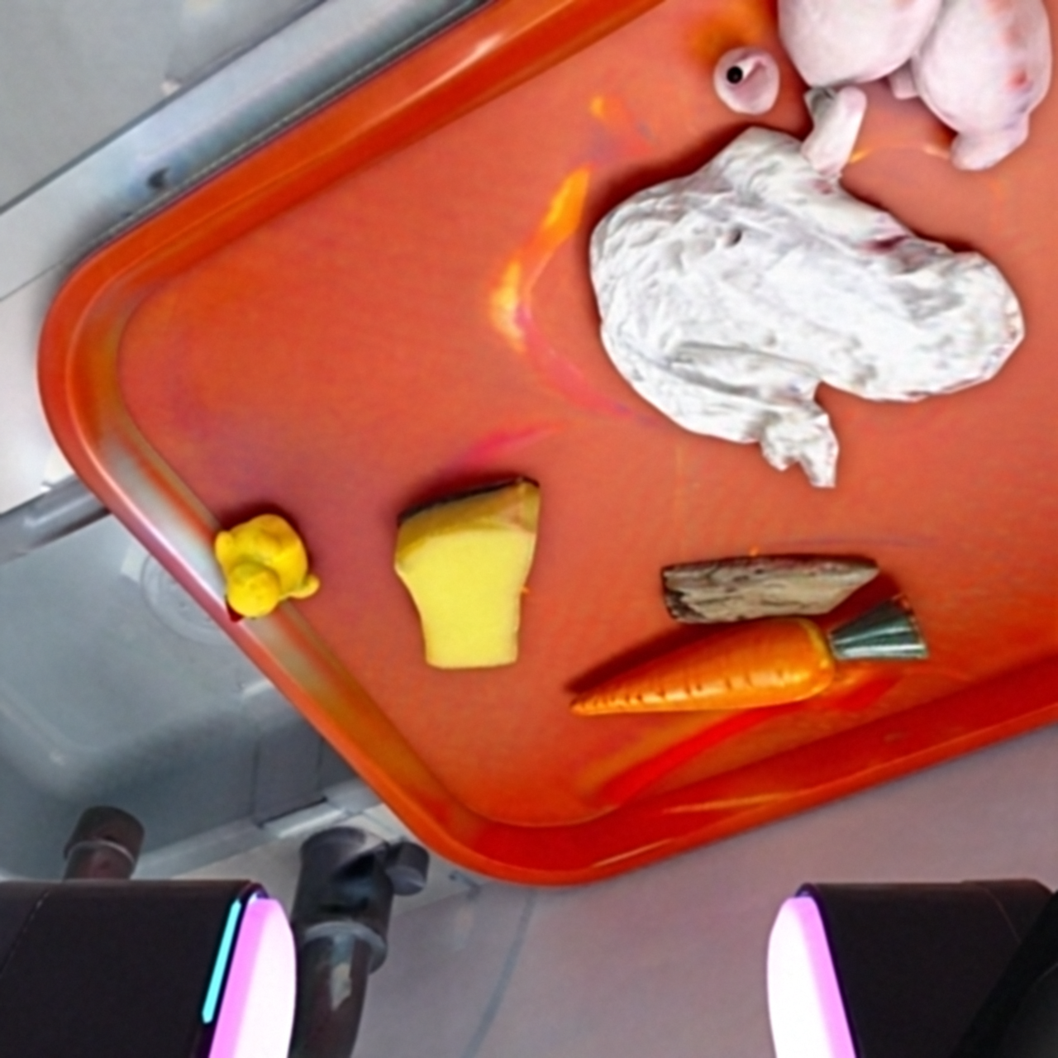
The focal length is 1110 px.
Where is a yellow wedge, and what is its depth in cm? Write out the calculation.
Position in the image: (493, 550)
Edges: (460, 667), (469, 487)
Size in pixels = sqrt((469 - 460)^2 + (667 - 487)^2) = 180 px
Physical size ≈ 6.1 cm
Distance from the camera = focal length * physical size / size in pixels = 1110 * 6.1 / 180 = 37.6 cm
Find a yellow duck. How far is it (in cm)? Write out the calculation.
Position in the image: (254, 587)
Edges: (242, 524), (276, 604)
Size in pixels = sqrt((276 - 242)^2 + (604 - 524)^2) = 87 px
Physical size ≈ 2.8 cm
Distance from the camera = focal length * physical size / size in pixels = 1110 * 2.8 / 87 = 35.7 cm
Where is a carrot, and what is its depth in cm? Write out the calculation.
Position in the image: (775, 664)
Edges: (572, 699), (923, 633)
Size in pixels = sqrt((923 - 572)^2 + (699 - 633)^2) = 357 px
Physical size ≈ 12.1 cm
Distance from the camera = focal length * physical size / size in pixels = 1110 * 12.1 / 357 = 37.6 cm
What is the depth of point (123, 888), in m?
0.119
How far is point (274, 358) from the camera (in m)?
0.332
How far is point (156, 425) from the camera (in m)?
0.346
